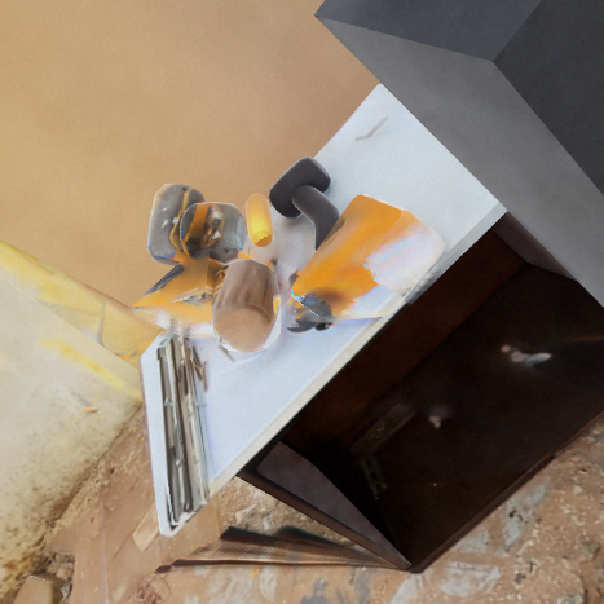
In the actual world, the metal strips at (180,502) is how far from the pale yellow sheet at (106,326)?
64.5 cm.
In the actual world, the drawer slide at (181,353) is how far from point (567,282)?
65.0 cm.
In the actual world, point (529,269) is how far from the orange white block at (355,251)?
63.9 cm.
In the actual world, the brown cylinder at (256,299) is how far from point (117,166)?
63.6 cm.
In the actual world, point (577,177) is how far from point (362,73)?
120.4 cm.
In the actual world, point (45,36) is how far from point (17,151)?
20.6 cm.
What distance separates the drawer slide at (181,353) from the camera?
96.3 cm.
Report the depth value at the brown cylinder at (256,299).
77.9 cm.
